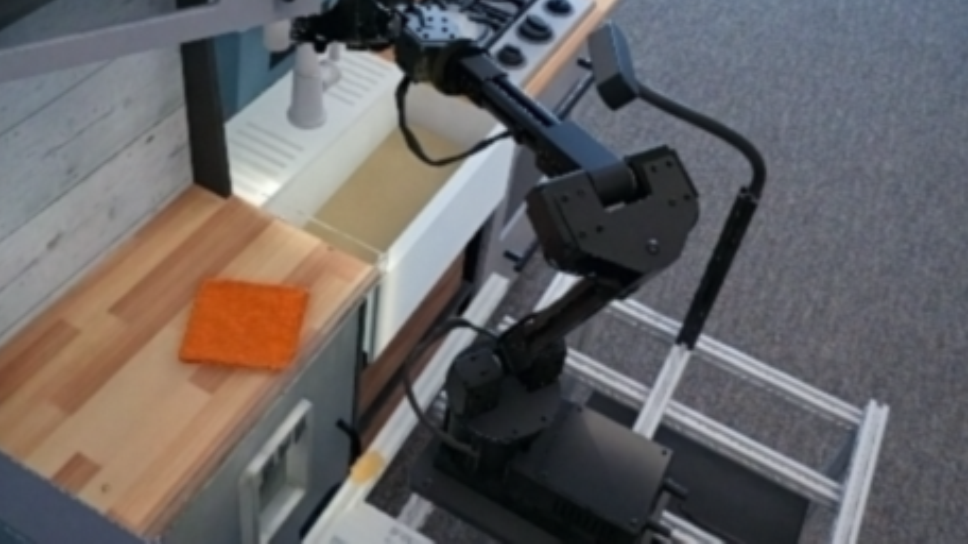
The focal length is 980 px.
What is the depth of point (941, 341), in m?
1.80
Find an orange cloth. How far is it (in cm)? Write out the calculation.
Location: (264, 319)
Endpoints: (189, 319), (300, 330)
Size in pixels = sqrt((300 - 189)^2 + (330 - 319)^2) = 112 px
True size ≈ 11.1 cm
Distance = focal length * true size / size in pixels = 980 * 11.1 / 112 = 97.1 cm
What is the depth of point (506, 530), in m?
0.84
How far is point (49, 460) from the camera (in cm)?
85.4
